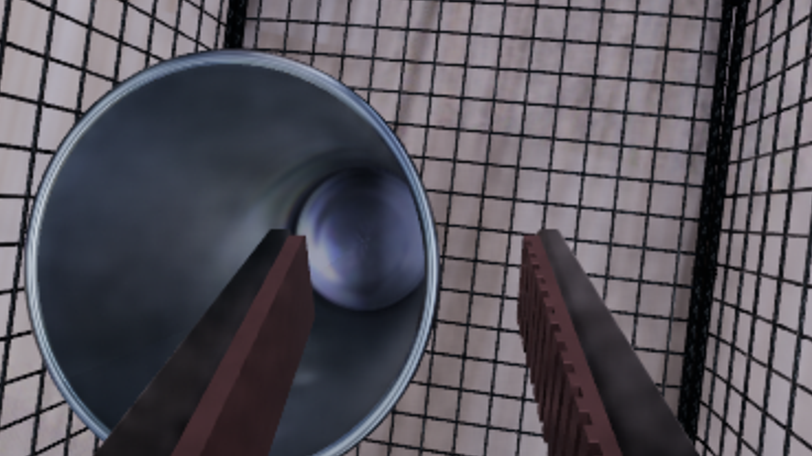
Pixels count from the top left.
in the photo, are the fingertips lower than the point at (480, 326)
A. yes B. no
B

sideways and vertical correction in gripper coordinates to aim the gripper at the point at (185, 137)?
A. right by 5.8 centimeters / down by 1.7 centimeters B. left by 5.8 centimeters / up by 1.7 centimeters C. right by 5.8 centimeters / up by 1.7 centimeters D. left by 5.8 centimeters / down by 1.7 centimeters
B

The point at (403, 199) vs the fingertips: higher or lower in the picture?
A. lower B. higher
B

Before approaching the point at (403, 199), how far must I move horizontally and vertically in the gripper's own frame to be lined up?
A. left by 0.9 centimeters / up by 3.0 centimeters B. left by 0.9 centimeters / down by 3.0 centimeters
B

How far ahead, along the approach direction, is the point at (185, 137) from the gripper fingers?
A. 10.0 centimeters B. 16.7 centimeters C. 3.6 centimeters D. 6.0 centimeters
C

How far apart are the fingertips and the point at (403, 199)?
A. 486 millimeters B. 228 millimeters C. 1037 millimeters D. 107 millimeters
D

